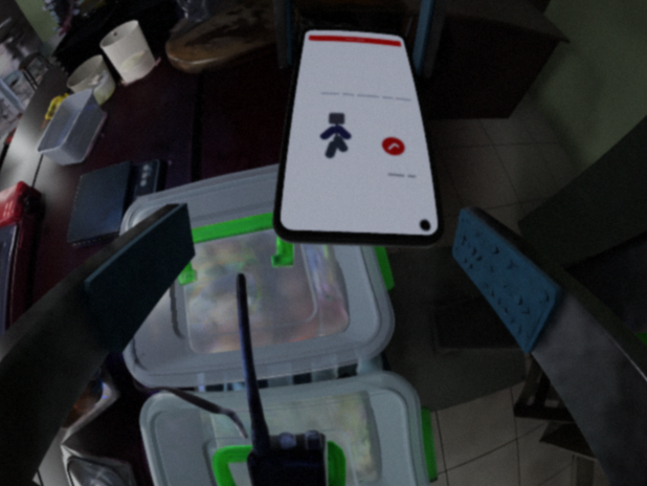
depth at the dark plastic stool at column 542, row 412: 33.7 inches
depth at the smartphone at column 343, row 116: 5.4 inches
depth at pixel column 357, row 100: 5.6 inches
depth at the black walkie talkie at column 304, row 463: 6.1 inches
